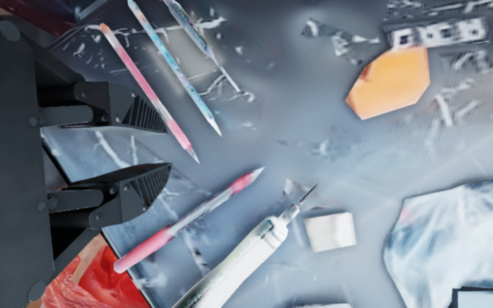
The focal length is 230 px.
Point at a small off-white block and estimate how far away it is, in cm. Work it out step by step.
Pixel: (322, 229)
Opposite edges: (308, 235), (354, 228)
Size in the image = sqrt((354 - 308)**2 + (235 - 228)**2) = 47 px
True size ~ 4.2 cm
Depth = focal length * true size / size in the image = 230 * 4.2 / 47 = 20.6 cm
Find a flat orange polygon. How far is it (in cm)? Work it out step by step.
Pixel: (400, 67)
Opposite edges: (349, 93), (428, 67)
Size in the image = sqrt((428 - 349)**2 + (93 - 67)**2) = 83 px
True size ~ 7.2 cm
Depth = focal length * true size / size in the image = 230 * 7.2 / 83 = 20.0 cm
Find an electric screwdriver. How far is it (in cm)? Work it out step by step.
Pixel: (237, 265)
Opposite edges: (241, 241), (262, 263)
Size in the image = sqrt((262 - 241)**2 + (263 - 241)**2) = 30 px
True size ~ 2.5 cm
Depth = focal length * true size / size in the image = 230 * 2.5 / 30 = 19.2 cm
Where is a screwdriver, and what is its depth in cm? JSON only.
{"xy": [190, 31], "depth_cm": 21.3}
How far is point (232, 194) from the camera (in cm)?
21.5
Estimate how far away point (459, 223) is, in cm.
20.2
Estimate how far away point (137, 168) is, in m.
0.159
